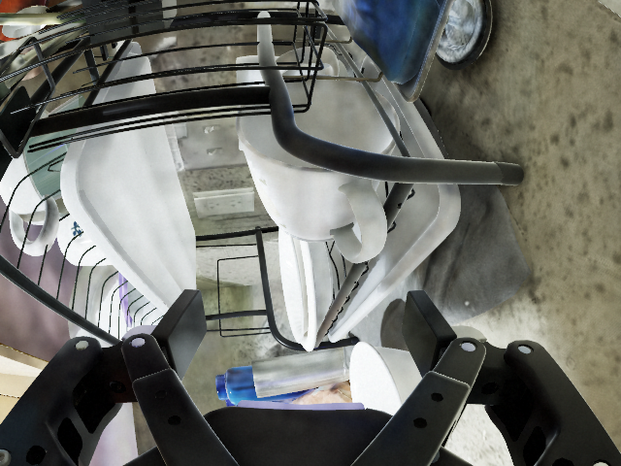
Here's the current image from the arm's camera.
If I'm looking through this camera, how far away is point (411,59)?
14.7 centimeters

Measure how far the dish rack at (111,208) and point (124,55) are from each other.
14.8 centimeters

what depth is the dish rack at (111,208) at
18.6 centimeters

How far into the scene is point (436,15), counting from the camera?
12.4 centimeters

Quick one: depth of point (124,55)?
21.5 centimeters

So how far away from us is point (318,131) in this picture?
25.9 centimeters

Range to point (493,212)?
18.5 centimeters

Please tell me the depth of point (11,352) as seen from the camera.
30.1 centimeters

